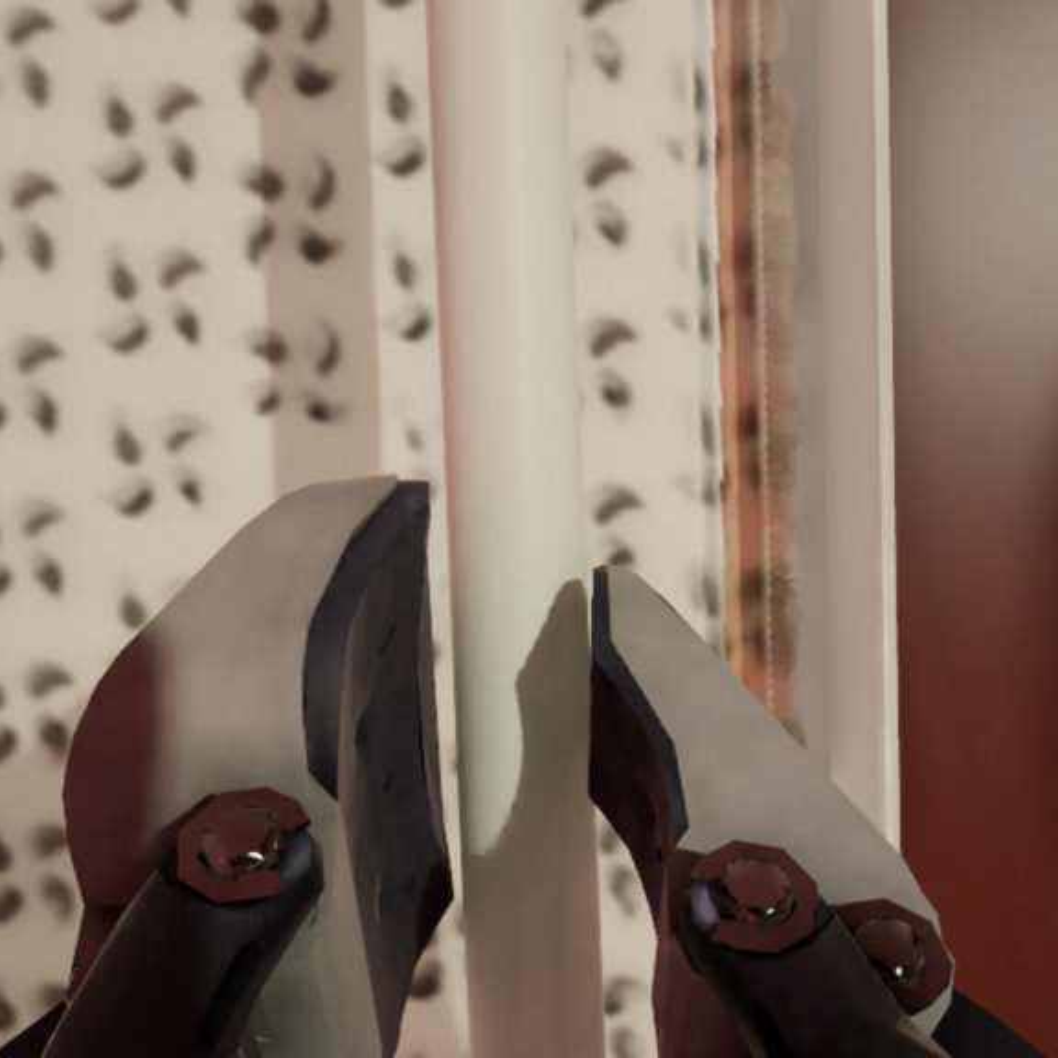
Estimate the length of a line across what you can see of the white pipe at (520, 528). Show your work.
Physical size ~ 1.5 cm
Edge pixels: (446, 531), (583, 526)
Apparent size = sqrt((583 - 446)**2 + (531 - 526)**2) = 137 px
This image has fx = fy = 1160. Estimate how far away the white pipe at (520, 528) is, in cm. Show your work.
Depth = focal length * physical size / apparent size = 1160 * 1.5 / 137 = 12.7 cm
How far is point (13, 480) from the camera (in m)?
0.19
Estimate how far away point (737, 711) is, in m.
0.10
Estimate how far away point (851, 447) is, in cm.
17.2
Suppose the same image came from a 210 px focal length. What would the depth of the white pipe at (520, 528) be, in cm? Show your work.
Depth = focal length * physical size / apparent size = 210 * 1.5 / 137 = 2.3 cm
